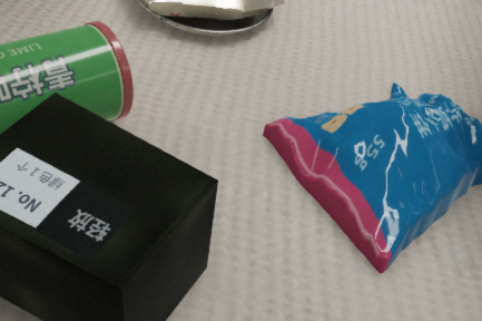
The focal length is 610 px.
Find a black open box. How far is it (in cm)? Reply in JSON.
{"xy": [31, 207], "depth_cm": 27.4}
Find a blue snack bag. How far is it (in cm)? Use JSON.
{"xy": [420, 145], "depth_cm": 42.6}
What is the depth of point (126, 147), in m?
0.312
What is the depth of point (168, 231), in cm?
27.6
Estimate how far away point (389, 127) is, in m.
0.432
